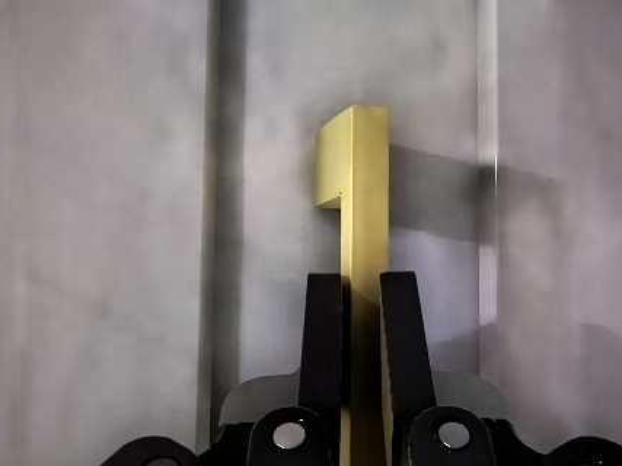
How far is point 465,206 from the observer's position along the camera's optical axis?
0.185 metres

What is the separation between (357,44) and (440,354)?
7.3 cm

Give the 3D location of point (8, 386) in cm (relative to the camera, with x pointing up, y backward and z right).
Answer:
(-3.0, -15.4, -5.8)

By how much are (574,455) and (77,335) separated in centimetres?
9.6

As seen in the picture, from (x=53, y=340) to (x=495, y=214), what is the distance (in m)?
0.100

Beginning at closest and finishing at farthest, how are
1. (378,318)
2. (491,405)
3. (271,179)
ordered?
(491,405) < (378,318) < (271,179)

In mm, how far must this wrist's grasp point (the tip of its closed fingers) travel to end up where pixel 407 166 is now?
40

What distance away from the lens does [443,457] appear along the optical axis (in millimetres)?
111

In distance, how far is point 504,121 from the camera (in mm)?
184

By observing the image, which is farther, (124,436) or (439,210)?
(439,210)

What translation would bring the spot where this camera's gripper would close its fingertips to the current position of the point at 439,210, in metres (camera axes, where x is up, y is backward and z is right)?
(0.020, -0.024, 0.019)

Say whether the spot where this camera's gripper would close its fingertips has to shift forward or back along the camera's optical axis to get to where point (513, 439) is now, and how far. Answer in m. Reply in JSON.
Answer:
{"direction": "back", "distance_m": 0.039}

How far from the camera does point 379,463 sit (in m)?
0.148

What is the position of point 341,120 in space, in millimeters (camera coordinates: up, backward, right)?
(23, -159, 6)

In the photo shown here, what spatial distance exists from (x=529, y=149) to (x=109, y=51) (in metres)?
0.096

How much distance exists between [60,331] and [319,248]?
0.056 m

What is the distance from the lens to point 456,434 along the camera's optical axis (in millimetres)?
114

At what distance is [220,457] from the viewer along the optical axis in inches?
4.67

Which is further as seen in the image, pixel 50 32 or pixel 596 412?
pixel 596 412

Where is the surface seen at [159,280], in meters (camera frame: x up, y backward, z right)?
(-0.010, -0.163, -0.031)

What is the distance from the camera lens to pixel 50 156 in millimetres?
160

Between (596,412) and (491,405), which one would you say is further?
(596,412)

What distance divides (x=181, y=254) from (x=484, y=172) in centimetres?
7.3

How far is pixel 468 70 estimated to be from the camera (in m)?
0.188

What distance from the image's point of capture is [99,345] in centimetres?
15.9

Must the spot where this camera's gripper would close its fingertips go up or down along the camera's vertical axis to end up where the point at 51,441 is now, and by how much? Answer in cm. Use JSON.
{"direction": "down", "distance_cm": 2.5}

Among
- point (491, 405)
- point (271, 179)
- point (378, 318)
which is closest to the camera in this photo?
point (491, 405)
